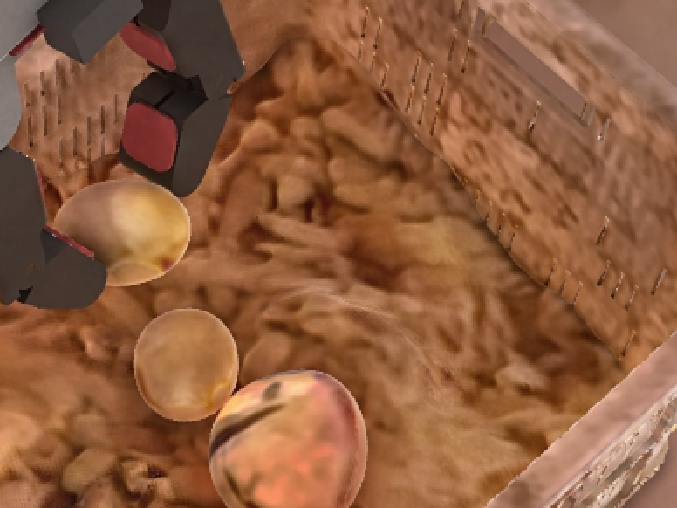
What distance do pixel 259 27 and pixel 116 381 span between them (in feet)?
0.82

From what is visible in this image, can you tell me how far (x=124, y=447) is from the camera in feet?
4.00

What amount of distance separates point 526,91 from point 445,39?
58 mm

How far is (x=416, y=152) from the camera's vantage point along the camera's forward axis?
4.581 ft

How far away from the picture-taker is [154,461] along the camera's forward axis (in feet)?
4.01

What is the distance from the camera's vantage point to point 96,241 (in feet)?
3.93

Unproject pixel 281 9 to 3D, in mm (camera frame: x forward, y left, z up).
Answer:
(1398, 33, 142)

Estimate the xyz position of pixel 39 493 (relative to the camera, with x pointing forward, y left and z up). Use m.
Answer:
(1.187, 0.148, -0.118)

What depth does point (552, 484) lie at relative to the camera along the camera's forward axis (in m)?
1.09

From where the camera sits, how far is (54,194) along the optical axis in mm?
1314

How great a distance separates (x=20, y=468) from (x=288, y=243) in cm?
23.1

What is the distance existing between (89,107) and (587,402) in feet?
1.07

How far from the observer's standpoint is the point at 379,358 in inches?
50.15

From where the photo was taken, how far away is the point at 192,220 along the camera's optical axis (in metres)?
1.33

